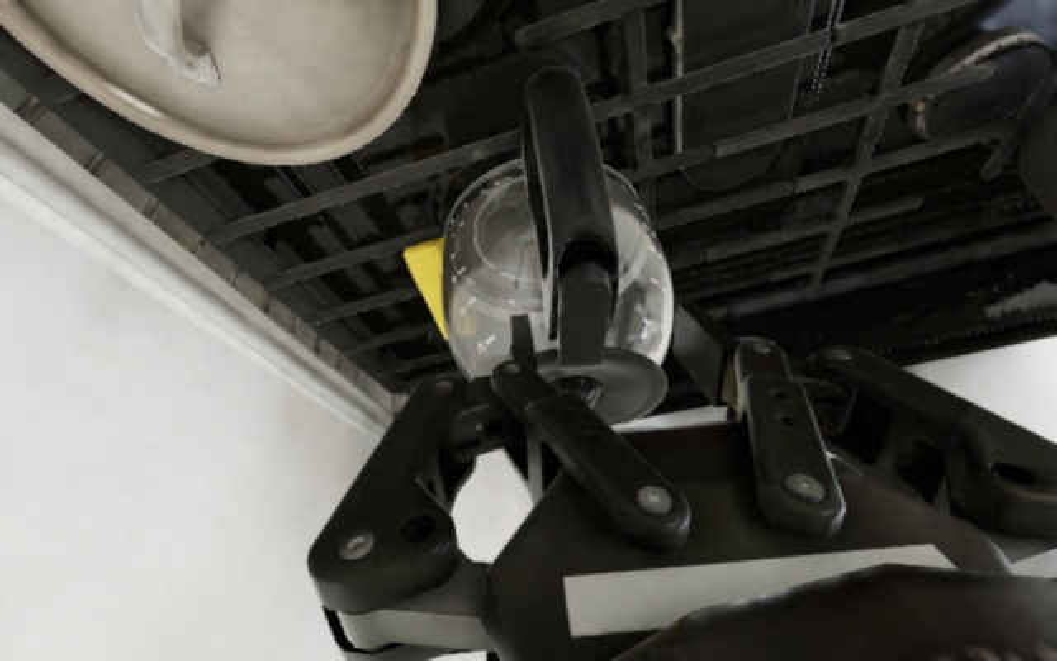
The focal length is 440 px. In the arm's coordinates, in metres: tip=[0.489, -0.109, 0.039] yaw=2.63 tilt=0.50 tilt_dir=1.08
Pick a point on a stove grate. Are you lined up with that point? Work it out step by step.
Stove grate: pixel (894, 71)
Going straight down, the gripper lands at: (594, 300)
Gap right in the image ≈ 0.200 m
Gap up in the image ≈ 0.014 m
Image right, in the arm's axes = (cos(yaw), sin(yaw)) = (cos(2.63), sin(2.63)) = (-0.872, 0.490)
Image up, in the arm's axes = (-sin(yaw), cos(yaw)) = (-0.490, -0.872)
Move = gap right · image right + gap up · image up = 0.200 · (-0.872, 0.490) + 0.014 · (-0.490, -0.872) = (-0.181, 0.086) m
New position = tip + move = (0.489, -0.109) + (-0.181, 0.086) = (0.308, -0.023) m
Length of the move = √((-0.181)² + 0.086²) = 0.200 m
Lined up (within 0.02 m)? 0.200 ≥ 0.02, so no
